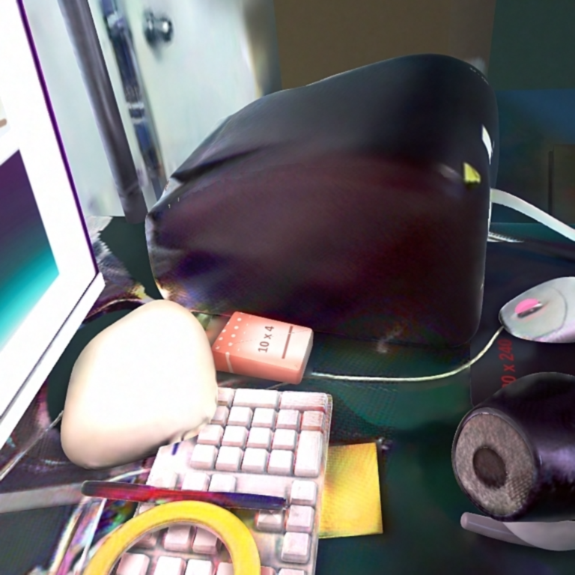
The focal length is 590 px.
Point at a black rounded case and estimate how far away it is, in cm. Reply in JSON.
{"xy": [367, 238], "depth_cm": 45.2}
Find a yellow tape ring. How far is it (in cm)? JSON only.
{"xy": [159, 516], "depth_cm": 37.2}
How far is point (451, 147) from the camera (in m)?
0.425
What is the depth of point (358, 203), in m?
0.435
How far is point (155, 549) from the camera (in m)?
0.371
